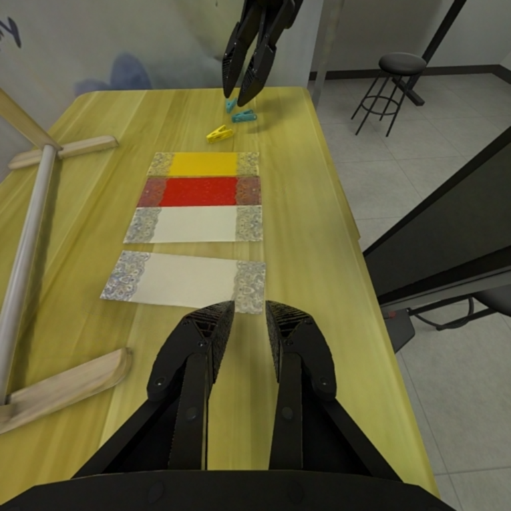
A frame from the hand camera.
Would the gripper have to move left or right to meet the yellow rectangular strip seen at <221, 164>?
left
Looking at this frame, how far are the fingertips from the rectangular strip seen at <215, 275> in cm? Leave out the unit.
8.7
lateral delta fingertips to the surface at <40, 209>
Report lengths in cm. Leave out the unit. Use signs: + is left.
+32.2
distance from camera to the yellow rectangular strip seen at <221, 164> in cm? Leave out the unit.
33.3
